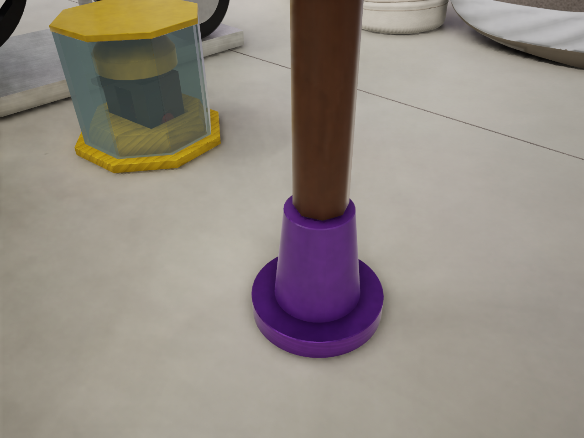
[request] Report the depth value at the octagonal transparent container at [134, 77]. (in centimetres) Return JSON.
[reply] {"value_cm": 22.8}
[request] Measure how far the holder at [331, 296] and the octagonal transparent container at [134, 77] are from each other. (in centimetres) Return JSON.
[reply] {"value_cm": 14.5}
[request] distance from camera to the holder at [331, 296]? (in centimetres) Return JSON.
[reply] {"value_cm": 15.4}
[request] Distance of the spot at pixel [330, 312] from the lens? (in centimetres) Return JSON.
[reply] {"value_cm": 15.8}
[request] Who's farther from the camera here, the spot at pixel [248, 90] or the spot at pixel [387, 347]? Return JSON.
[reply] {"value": "spot at pixel [248, 90]"}
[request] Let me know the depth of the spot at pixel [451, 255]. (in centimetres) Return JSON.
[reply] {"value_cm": 19.8}
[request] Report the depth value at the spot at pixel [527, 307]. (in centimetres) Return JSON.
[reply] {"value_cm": 17.5}
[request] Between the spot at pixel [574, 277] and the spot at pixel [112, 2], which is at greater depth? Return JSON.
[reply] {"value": "spot at pixel [112, 2]"}
